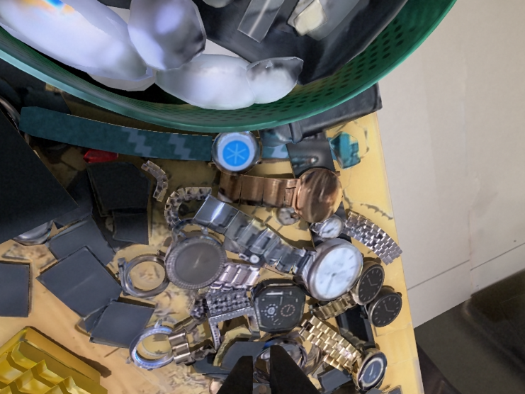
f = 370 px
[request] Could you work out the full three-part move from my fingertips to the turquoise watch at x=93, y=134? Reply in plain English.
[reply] Move 0.090 m to the left, 0.051 m up and 0.119 m forward.
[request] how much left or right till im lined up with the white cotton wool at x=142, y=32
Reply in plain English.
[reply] About 0.044 m to the left.
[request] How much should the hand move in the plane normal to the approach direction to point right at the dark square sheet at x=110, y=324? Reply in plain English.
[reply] The in-plane displacement from the gripper axis to the dark square sheet at x=110, y=324 amounts to 0.103 m to the left and 0.083 m down.
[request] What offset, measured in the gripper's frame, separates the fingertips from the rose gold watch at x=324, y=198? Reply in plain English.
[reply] It's 0.044 m to the right, 0.006 m up and 0.152 m forward.
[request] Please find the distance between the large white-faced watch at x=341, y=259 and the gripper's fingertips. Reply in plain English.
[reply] About 0.180 m.
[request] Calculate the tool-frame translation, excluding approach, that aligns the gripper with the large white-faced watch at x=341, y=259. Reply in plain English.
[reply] The sideways and vertical offset from the gripper's axis to the large white-faced watch at x=341, y=259 is 0.061 m to the right and 0.043 m down.
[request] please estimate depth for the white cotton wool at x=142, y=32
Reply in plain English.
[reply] Approximately 0.137 m.
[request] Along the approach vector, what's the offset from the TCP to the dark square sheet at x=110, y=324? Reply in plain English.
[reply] About 0.145 m along the axis.
